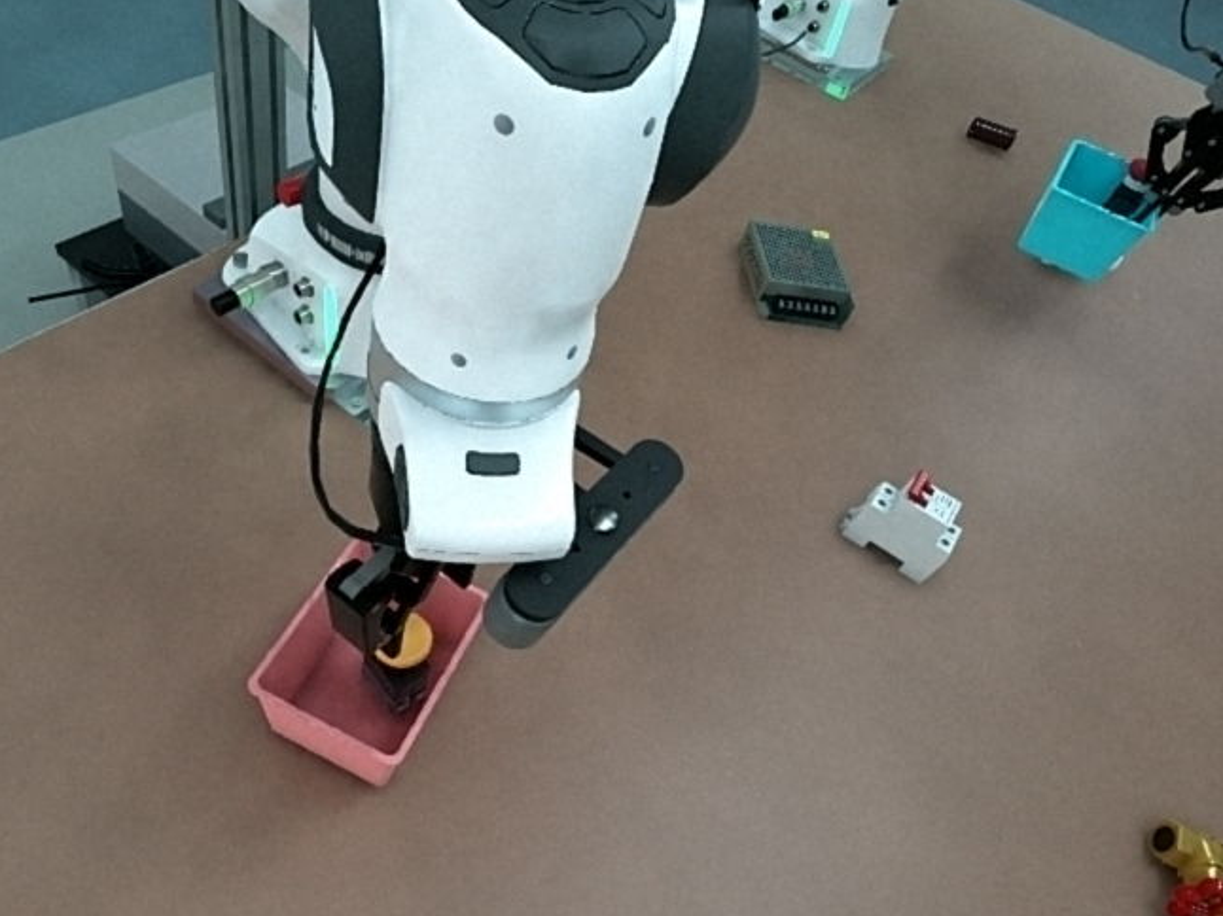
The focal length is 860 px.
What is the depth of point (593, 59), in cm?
22.8
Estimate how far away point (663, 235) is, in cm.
102.7
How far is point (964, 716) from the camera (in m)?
0.71
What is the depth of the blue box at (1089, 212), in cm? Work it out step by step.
True size: about 10.4 cm
Endpoints: (1047, 191), (1141, 238)
Size in the image = sqrt((1141 - 1047)^2 + (238 - 191)^2) = 105 px
Depth = focal length * true size / size in the image = 860 * 10.4 / 105 = 85.2 cm
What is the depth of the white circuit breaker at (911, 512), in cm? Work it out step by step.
True size: about 6.9 cm
Endpoints: (887, 551), (930, 484)
Size in the image = sqrt((930 - 887)^2 + (551 - 484)^2) = 80 px
Depth = focal length * true size / size in the image = 860 * 6.9 / 80 = 74.2 cm
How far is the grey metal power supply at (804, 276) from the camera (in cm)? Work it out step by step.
True size: about 11.8 cm
Endpoints: (742, 268), (847, 282)
Size in the image = sqrt((847 - 742)^2 + (282 - 268)^2) = 106 px
Depth = focal length * true size / size in the image = 860 * 11.8 / 106 = 95.7 cm
